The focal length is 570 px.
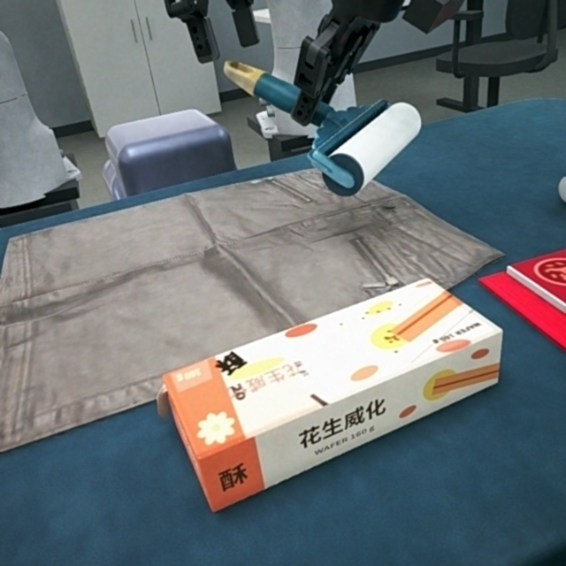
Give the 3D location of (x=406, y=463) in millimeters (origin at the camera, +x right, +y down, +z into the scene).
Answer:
(78, 114, 358)

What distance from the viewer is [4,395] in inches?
18.15

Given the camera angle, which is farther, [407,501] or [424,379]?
[424,379]

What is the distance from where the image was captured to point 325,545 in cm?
31.6

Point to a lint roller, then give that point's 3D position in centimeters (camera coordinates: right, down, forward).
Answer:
(343, 158), at (5.5, -11.4, 51.9)

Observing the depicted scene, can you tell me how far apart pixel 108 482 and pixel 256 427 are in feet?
0.38

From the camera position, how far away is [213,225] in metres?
0.70

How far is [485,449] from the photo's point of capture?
0.36 m

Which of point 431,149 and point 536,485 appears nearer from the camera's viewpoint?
point 536,485

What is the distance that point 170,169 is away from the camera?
3.285ft

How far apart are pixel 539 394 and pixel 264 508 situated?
20.5 centimetres

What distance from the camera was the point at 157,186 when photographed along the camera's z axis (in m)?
1.01

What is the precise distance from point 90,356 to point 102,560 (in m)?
0.20

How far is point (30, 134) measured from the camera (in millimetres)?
826

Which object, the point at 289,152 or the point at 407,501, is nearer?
the point at 407,501

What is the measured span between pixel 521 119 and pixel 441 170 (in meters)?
0.26

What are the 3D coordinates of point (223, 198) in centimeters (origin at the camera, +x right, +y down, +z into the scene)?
(-8.2, -11.6, 77.8)

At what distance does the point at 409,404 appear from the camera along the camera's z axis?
1.234 feet
